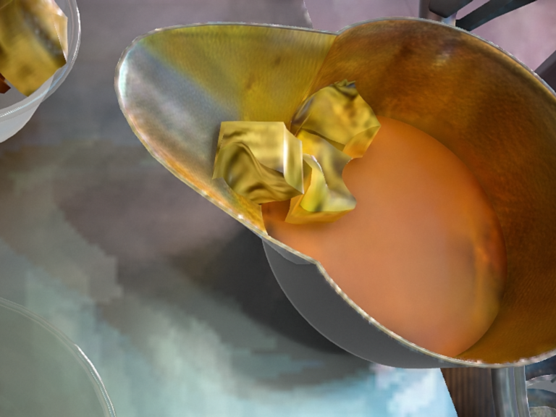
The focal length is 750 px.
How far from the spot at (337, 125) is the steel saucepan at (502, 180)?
13.0 centimeters

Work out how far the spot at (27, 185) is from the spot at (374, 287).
22.3 centimeters

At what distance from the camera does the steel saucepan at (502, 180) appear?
51.1 centimeters

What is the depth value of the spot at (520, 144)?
49.5 centimeters

